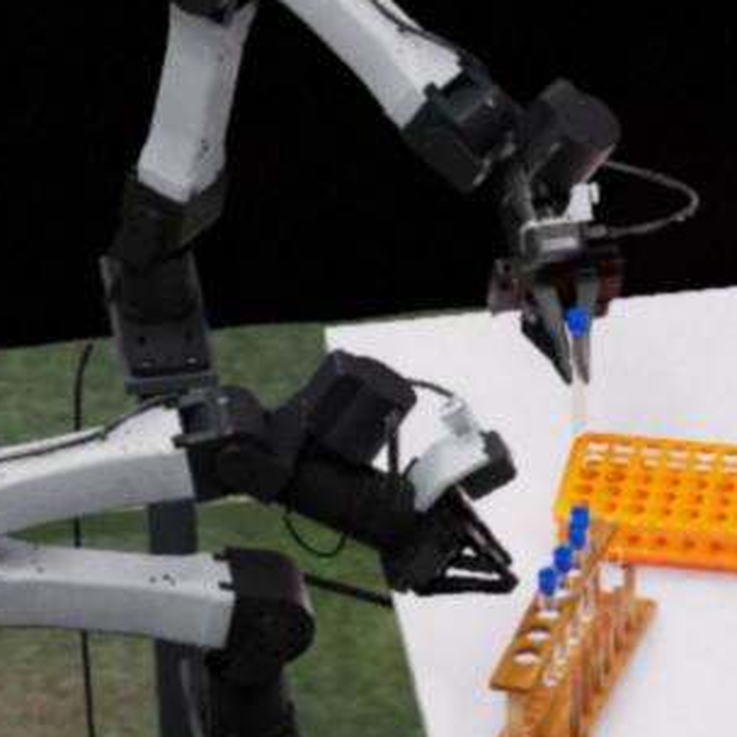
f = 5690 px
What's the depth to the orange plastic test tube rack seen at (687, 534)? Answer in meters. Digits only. 4.53
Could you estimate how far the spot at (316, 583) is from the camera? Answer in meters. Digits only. 5.57
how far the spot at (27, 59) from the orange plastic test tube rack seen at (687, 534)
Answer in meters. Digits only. 1.45
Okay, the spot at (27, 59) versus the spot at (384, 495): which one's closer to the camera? spot at (384, 495)
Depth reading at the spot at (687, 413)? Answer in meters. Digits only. 4.76
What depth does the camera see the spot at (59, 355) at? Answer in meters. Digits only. 5.94
